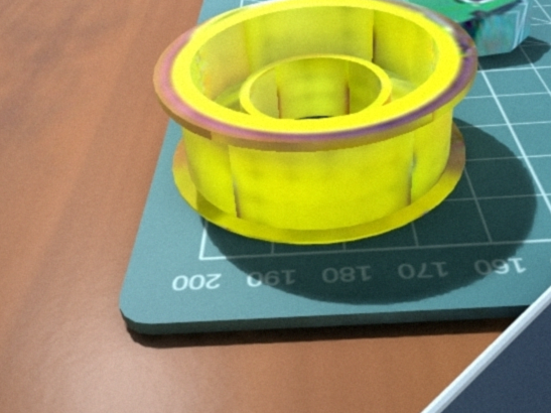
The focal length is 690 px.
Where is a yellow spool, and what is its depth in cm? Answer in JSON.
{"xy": [273, 179], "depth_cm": 9.4}
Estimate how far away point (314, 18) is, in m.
0.124
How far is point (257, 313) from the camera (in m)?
0.086
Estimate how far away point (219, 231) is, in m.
0.100
